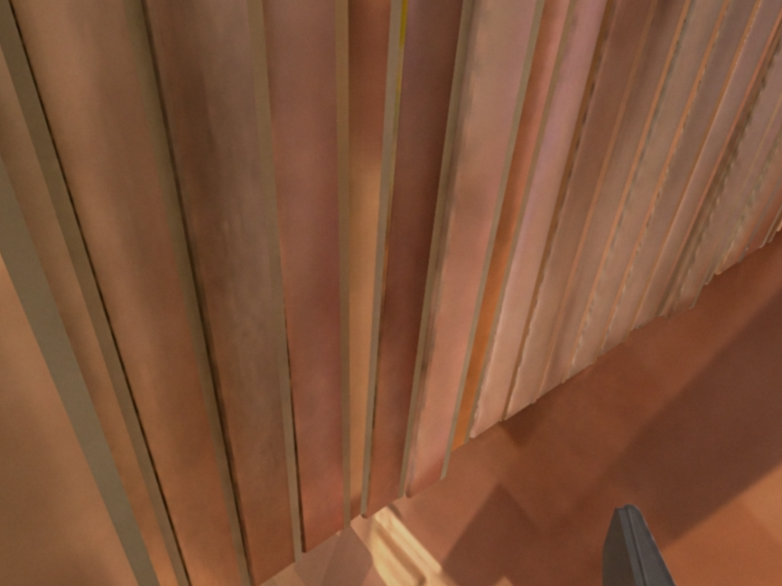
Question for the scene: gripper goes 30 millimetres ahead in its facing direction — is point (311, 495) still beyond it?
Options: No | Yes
Yes
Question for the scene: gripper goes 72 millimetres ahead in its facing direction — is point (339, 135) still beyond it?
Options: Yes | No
No
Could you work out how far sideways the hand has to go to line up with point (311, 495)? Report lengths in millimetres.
9 millimetres to the left
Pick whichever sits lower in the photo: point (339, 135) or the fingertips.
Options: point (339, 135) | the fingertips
the fingertips
